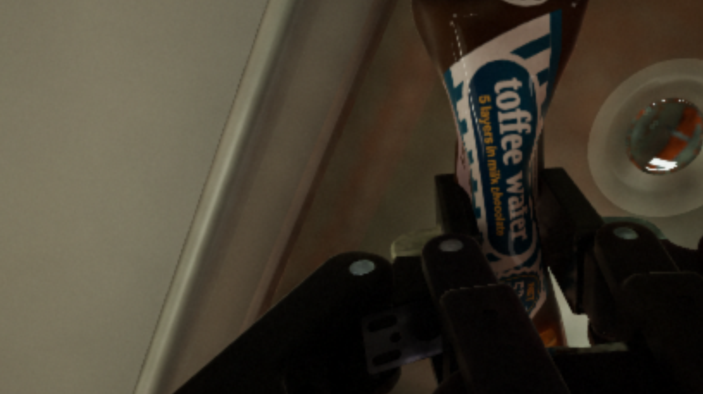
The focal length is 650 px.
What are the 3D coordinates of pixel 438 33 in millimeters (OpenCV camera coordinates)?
(18, -33, 131)

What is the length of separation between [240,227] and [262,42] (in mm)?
72

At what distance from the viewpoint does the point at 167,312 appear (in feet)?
0.891

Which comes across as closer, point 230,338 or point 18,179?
point 18,179

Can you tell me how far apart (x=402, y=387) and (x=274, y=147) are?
21.9 centimetres

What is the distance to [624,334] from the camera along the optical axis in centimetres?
10.8

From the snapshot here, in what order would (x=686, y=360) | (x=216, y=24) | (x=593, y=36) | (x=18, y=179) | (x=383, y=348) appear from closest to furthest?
1. (x=686, y=360)
2. (x=383, y=348)
3. (x=216, y=24)
4. (x=18, y=179)
5. (x=593, y=36)

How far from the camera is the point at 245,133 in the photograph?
0.784 feet

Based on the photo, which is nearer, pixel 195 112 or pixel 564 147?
pixel 195 112

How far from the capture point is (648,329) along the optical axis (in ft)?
0.314

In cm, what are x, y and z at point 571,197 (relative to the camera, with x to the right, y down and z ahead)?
(5.1, 0.0, 14.9)

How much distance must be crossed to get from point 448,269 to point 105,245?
18.3cm

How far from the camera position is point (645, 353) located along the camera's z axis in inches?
3.81

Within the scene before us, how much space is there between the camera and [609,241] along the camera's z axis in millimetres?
123

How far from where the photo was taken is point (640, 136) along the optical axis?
1.182 feet

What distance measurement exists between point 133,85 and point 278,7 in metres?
0.060

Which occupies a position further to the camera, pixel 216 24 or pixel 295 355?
pixel 216 24

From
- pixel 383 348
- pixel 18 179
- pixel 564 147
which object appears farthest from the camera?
pixel 564 147

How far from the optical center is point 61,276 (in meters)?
0.268

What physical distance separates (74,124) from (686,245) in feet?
1.090

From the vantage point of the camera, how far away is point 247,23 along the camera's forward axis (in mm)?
226

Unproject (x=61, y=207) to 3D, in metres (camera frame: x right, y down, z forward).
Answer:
(-0.111, 0.004, 0.256)

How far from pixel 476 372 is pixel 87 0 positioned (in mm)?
196
